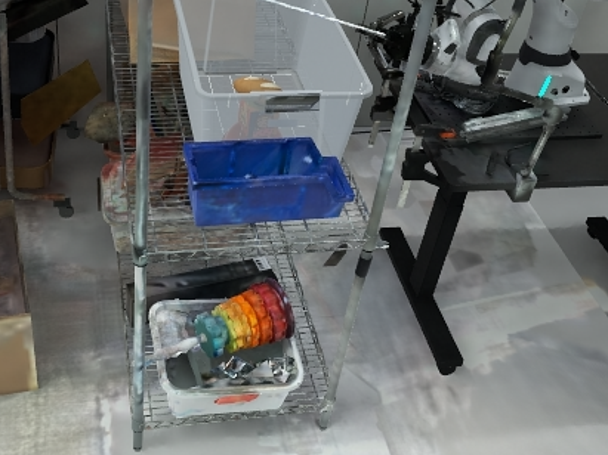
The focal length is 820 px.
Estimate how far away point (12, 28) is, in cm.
234.7
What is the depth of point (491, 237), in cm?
294.2
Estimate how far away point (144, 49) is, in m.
1.382
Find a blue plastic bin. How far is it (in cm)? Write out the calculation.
Pixel: (221, 192)
Edges: (266, 139), (272, 221)
Size in the image = √((272 - 266)² + (221 - 139)²) = 82 px
Actual size ≈ 18.1 cm
Distance = focal length × actual size / size in the image = 820 × 18.1 / 82 = 181.0 cm
